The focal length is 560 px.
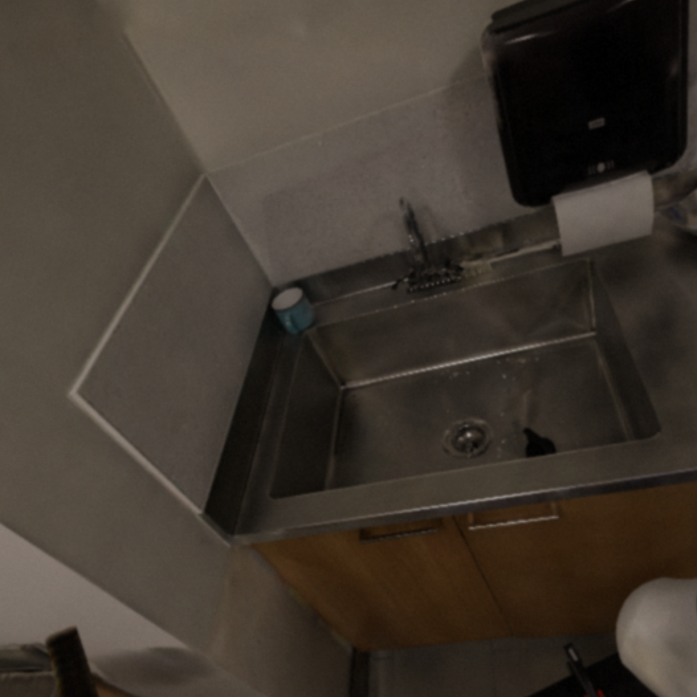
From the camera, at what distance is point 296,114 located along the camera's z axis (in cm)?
131.2

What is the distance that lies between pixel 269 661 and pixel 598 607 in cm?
79.2

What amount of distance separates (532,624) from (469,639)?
0.637ft

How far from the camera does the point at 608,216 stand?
1.182 m

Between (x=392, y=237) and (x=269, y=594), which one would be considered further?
(x=392, y=237)

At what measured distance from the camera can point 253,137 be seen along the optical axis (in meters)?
1.359

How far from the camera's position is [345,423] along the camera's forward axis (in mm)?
1621

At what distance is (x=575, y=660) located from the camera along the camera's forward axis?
0.817 meters

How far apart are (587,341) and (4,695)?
1.537m

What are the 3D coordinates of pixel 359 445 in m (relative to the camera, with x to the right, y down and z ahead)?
(0.032, 0.270, 1.540)

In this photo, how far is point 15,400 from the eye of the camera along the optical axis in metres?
0.801

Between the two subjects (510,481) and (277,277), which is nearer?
(510,481)

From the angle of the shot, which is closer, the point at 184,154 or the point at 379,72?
the point at 379,72

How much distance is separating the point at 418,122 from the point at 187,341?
0.715m

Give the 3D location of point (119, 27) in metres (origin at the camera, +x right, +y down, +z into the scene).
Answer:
(-0.483, -0.681, 1.226)

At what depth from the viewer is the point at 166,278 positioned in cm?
117.0

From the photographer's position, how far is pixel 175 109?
1332 millimetres
